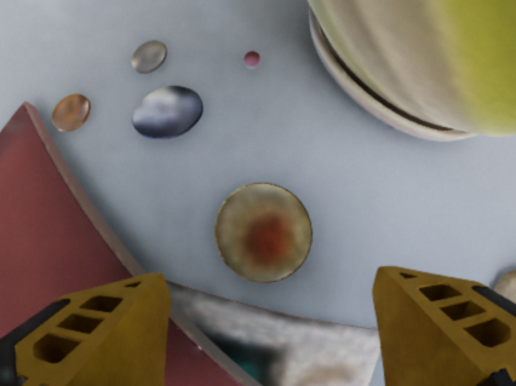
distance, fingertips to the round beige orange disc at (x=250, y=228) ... 0.04 metres
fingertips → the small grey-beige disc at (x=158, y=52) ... 0.14 metres
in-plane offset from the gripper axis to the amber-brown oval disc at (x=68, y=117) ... 0.12 metres left and 0.04 metres up
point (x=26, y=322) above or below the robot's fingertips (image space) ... below
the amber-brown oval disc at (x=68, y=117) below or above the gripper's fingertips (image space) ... above
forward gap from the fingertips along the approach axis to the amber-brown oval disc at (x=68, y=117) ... 0.08 metres
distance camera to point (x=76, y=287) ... 0.11 metres
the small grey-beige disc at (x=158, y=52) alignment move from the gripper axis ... 0.06 metres left and 0.07 metres up
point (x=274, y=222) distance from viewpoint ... 0.13 metres
